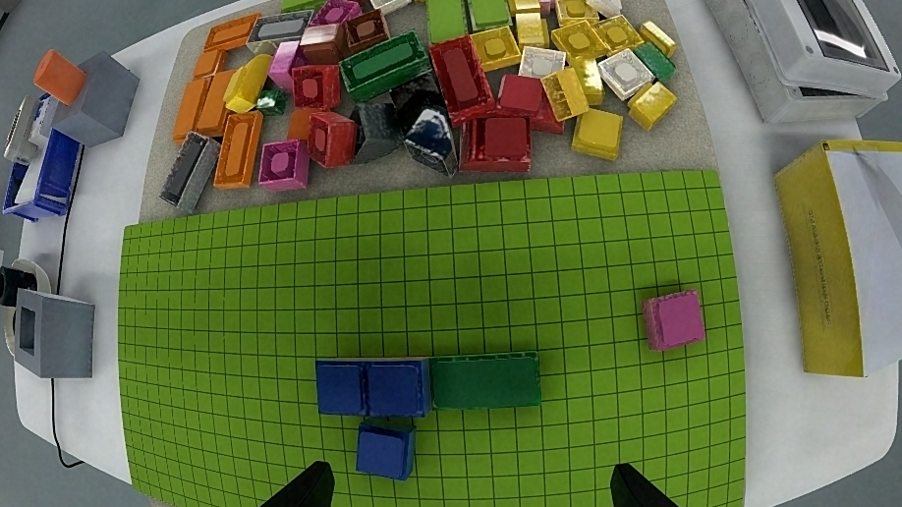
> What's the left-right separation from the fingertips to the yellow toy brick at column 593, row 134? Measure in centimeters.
right by 7.9
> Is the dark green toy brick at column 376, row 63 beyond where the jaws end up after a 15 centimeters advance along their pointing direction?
Yes.
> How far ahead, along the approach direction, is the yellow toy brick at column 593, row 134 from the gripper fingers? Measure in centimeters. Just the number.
18.9
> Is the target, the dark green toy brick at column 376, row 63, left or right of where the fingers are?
left
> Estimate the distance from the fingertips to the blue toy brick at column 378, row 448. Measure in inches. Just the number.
5.1
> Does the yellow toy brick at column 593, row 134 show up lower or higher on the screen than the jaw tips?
Higher.
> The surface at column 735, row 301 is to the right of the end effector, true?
Yes.
